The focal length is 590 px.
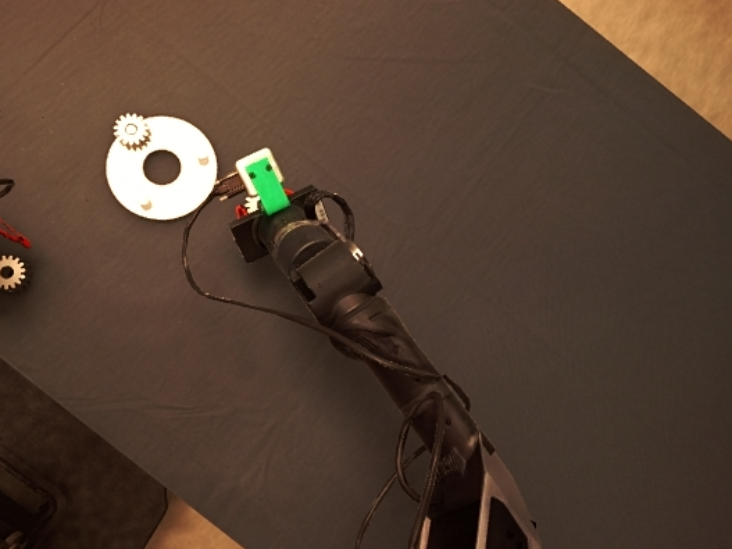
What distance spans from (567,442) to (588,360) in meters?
0.116

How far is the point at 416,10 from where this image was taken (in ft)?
2.848

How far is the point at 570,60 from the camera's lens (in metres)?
0.902

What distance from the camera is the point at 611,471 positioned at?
2.704 ft

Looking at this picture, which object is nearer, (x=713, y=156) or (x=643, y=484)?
(x=643, y=484)

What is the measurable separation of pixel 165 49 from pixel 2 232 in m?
0.328

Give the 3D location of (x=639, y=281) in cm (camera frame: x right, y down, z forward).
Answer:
(39.6, 1.0, 87.1)

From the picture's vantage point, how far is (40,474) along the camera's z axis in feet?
4.011

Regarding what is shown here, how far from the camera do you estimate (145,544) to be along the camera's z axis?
1236 mm

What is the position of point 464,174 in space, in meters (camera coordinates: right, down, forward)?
(0.140, -0.143, 0.846)

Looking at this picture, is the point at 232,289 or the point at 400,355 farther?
the point at 232,289

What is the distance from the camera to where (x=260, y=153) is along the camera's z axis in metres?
0.624

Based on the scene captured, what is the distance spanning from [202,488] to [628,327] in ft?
2.030

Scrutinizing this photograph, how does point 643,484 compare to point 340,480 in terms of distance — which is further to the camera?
point 643,484

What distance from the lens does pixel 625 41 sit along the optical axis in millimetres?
1982

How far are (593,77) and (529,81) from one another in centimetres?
10.5

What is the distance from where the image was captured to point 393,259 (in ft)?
2.661
